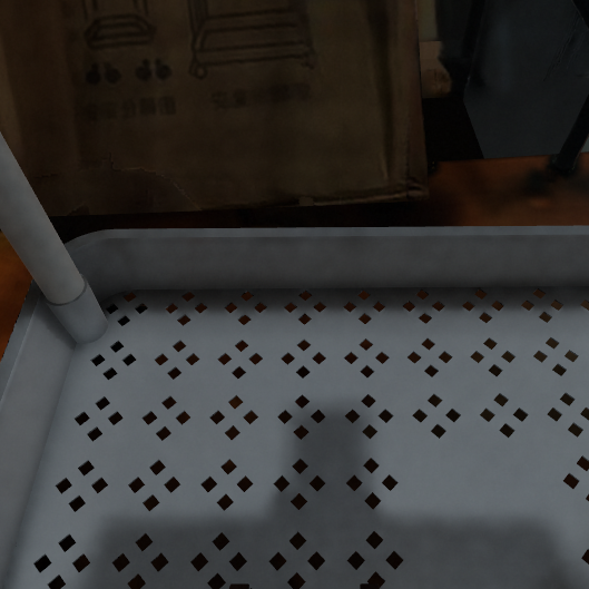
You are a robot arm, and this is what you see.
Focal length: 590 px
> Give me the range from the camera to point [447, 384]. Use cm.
24.8 centimetres
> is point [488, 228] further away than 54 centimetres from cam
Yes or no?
no
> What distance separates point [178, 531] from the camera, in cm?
22.0 centimetres
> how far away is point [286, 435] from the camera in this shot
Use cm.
24.0 centimetres
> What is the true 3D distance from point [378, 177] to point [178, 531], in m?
0.202 metres
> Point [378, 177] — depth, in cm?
32.1 centimetres
